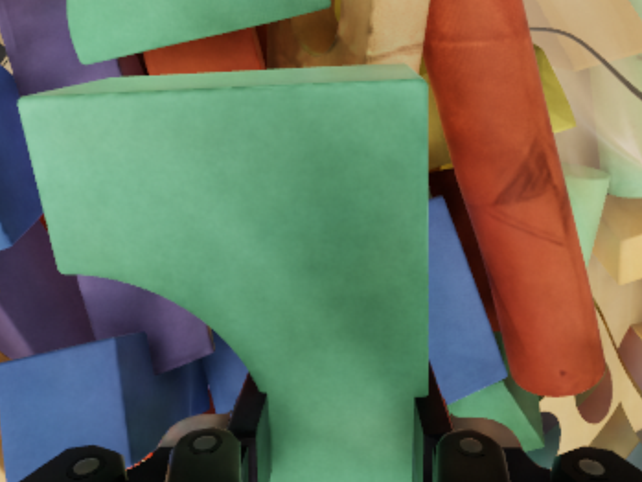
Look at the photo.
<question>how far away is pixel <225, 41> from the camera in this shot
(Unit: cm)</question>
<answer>Maybe 17.4 cm.</answer>
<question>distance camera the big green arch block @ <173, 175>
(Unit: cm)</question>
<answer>The depth is 9.9 cm.</answer>
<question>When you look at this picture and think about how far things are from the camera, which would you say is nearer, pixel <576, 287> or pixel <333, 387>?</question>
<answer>Pixel <333, 387> is the nearer one.</answer>
